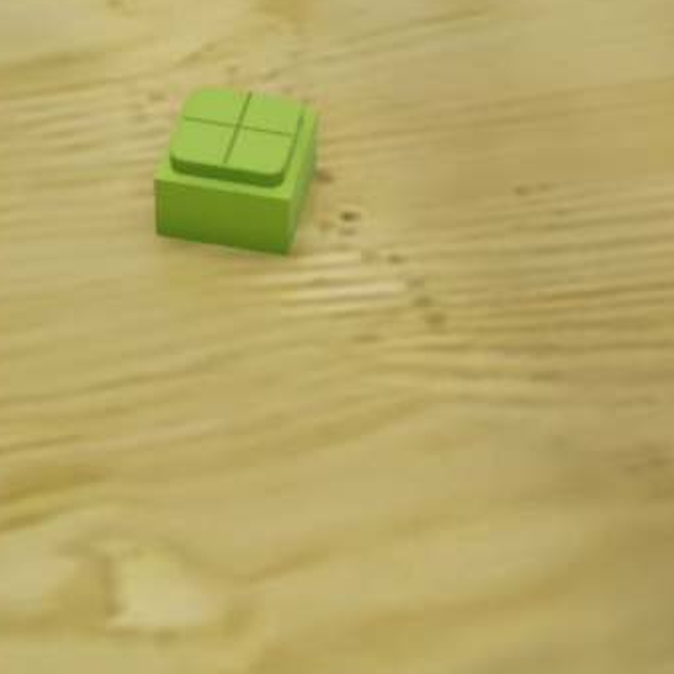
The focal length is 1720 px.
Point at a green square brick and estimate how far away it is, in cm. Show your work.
Pixel: (218, 196)
Opposite edges: (223, 245), (247, 92)
Size in pixels = √((247 − 223)² + (245 − 92)²) = 155 px
Real size ≈ 3.7 cm
Depth = focal length × real size / size in pixels = 1720 × 3.7 / 155 = 41.1 cm
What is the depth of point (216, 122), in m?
0.41
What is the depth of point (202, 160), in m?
0.40
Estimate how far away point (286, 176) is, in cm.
40.2
